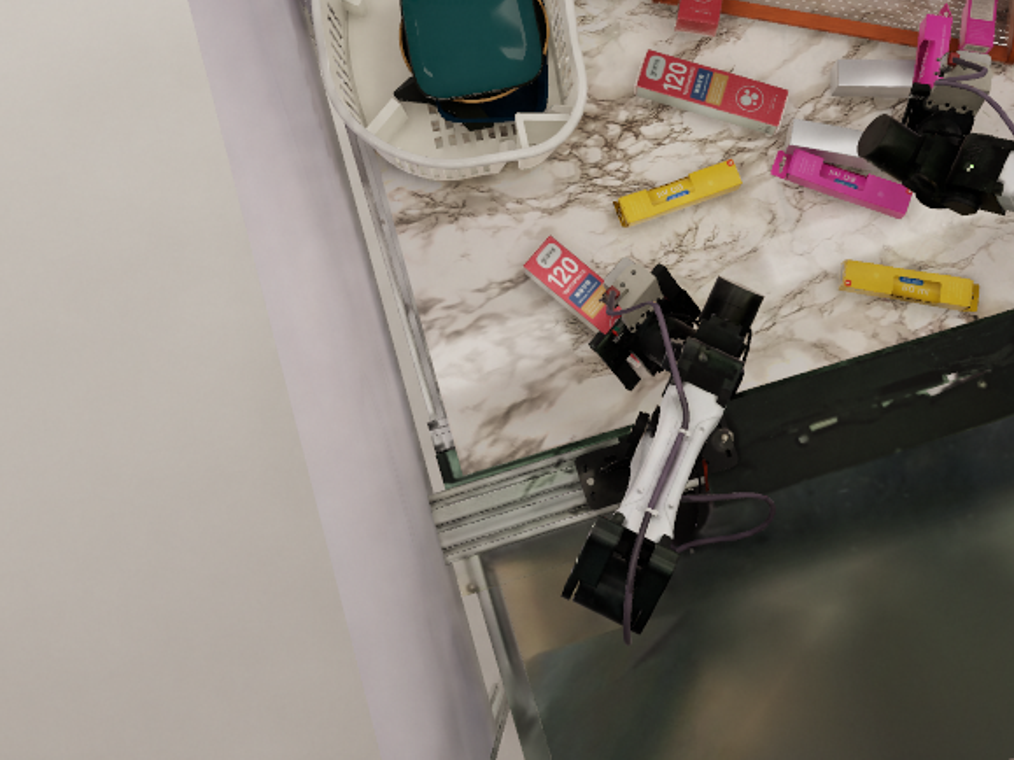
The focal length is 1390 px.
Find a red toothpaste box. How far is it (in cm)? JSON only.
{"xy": [703, 84], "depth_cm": 185.7}
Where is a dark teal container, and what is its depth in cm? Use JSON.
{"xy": [445, 37], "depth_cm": 185.4}
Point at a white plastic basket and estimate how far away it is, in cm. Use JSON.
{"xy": [538, 133], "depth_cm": 182.7}
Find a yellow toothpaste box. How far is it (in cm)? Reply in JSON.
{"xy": [871, 274], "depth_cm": 179.3}
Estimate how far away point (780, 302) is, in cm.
182.4
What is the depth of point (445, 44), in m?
1.852
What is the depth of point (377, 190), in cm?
190.8
